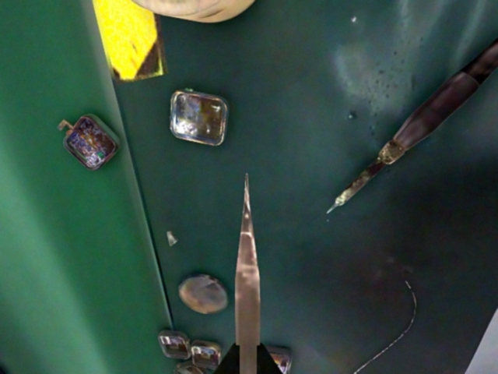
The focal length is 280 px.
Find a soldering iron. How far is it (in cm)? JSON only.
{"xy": [454, 99], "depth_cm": 17.1}
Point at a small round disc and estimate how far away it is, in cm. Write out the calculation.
Pixel: (210, 298)
Edges: (179, 285), (228, 302)
Size in the image = √((228 - 179)² + (302 - 285)²) = 52 px
Real size ≈ 5.6 cm
Depth = focal length × real size / size in the image = 280 × 5.6 / 52 = 30.2 cm
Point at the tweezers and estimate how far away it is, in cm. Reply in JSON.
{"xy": [248, 316], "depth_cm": 12.3}
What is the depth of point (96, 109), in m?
0.233
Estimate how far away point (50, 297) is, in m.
0.365
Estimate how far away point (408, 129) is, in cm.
18.5
